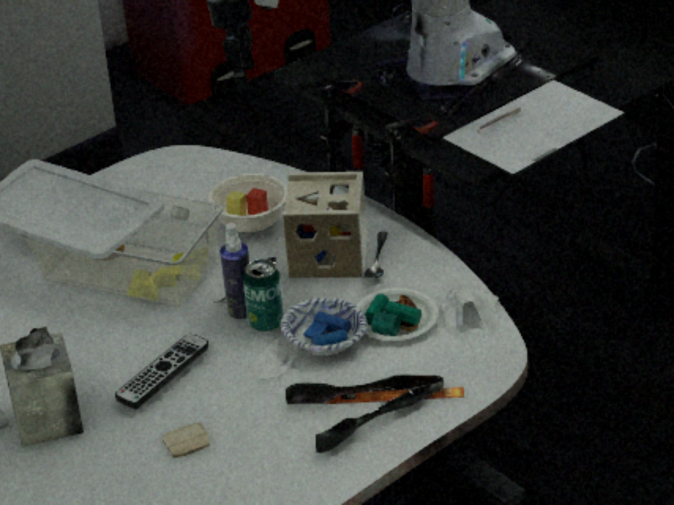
farther from camera: the silver tissue box at (x=43, y=352) or point (x=395, y=210)? Reply in plain English.
Given the silver tissue box at (x=43, y=352) and point (x=395, y=210), the farther one from the lens is point (x=395, y=210).

farther from camera: the remote control at (x=172, y=365) or point (x=157, y=134)? Reply in plain English.
Given the remote control at (x=172, y=365) and point (x=157, y=134), the farther one from the lens is point (x=157, y=134).

How far from the camera would you say point (x=420, y=300) is? Reply in plain English.
The camera sees point (x=420, y=300) at a depth of 3.36 m.

Is the white flat sheet at (x=499, y=136) nearer the camera than point (x=659, y=377) is?
yes

Estimate how far point (x=659, y=377) lies from the remote control at (x=172, y=365) in the physical scene. Reply in plain English.
The distance from the remote control at (x=172, y=365) to point (x=659, y=377) is 1.51 m.

Straight-line distance, the white flat sheet at (x=499, y=136) to the white bin lid at (x=30, y=188)? Reply in plain English.
The vector from the white flat sheet at (x=499, y=136) to the white bin lid at (x=30, y=188) has a length of 0.89 m.

Camera-to-white bin lid at (x=30, y=188) range? Reply in plain English.
Along the camera's viewing axis, the white bin lid at (x=30, y=188) is 3.55 m out.

I'd like the distance from the camera to point (x=366, y=458). Reply in plain English.
The depth of point (x=366, y=458) is 3.04 m.

